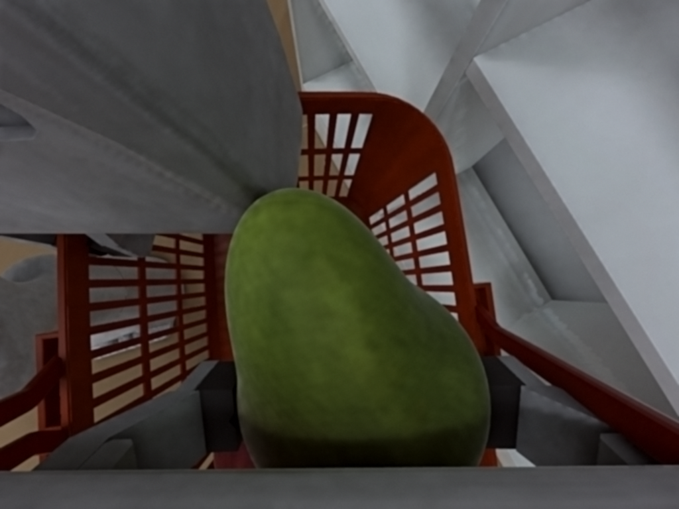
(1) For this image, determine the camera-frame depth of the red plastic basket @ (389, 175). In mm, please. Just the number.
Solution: 177
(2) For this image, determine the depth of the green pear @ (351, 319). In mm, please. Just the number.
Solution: 46
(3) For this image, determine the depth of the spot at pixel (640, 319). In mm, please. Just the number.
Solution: 146
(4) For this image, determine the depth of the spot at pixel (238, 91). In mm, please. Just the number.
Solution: 46
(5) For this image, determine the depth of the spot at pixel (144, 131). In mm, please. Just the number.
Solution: 35
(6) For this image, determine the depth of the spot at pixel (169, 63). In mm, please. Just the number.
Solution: 34
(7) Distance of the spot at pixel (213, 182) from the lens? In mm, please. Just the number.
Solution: 47
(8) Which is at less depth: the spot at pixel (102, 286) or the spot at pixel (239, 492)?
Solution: spot at pixel (239, 492)
